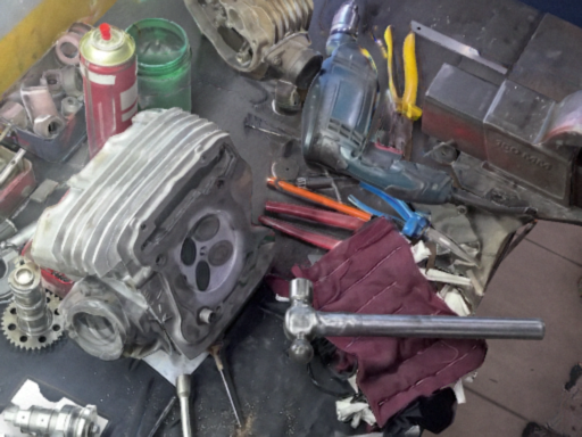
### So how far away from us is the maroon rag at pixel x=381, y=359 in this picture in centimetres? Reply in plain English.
Estimated at 93.9 cm.

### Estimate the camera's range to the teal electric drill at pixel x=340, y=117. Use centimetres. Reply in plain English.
105.8 cm or so.

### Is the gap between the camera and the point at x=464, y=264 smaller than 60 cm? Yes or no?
no

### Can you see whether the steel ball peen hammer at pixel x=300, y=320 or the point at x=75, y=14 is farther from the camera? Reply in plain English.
The point at x=75, y=14, by depth.

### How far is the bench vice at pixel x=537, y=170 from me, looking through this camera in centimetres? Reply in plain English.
Somewhere near 105.8 cm.

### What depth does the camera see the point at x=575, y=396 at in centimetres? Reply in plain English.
Depth: 208.3 cm.

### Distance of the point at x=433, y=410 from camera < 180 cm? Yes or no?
yes

